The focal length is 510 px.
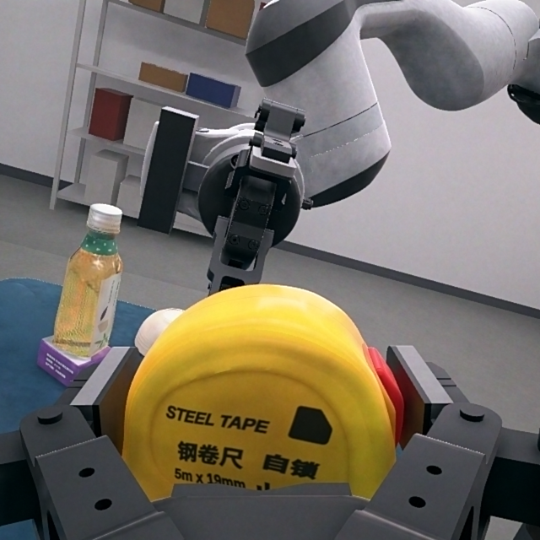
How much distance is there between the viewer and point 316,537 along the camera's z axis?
7.7 centimetres

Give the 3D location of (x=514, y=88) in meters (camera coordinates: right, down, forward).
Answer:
(0.335, -0.249, 0.698)

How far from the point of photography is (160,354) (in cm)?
12.1

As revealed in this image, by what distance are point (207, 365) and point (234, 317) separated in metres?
0.01

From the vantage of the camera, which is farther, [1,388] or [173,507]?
[1,388]

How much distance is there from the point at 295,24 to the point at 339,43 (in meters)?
0.04

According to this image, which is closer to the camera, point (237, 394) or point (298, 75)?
point (237, 394)

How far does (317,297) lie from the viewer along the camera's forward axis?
13.8 cm

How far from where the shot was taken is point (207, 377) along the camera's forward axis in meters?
0.12

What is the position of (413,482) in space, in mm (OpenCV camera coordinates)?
(22, 33, 80)

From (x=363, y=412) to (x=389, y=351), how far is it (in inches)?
1.25

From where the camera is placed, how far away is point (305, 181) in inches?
18.46

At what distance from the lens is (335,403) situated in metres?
0.12

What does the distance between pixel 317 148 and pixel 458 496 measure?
1.326ft

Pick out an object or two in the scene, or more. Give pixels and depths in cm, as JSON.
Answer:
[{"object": "amber tea bottle", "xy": [87, 275], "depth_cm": 63.9}]

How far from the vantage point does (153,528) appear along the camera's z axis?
67 mm

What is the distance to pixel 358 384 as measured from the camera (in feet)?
0.39

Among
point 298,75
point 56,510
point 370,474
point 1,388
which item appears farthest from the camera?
point 1,388
